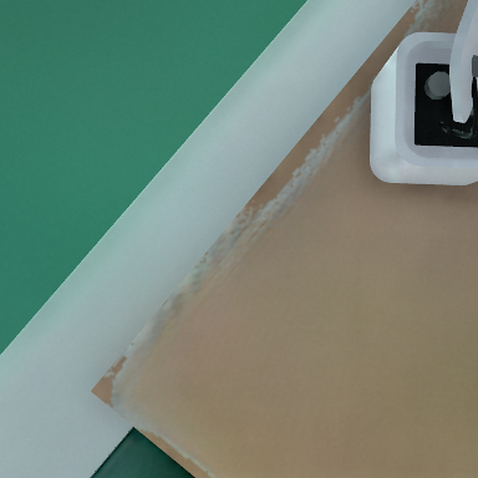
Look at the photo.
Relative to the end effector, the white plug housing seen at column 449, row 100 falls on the right.
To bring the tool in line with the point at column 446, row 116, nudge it right.
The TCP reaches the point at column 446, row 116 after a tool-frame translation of 5 cm right, 4 cm up and 8 cm forward.
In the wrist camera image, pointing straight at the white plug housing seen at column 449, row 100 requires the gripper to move up.
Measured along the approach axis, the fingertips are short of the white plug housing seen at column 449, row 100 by 8 cm.
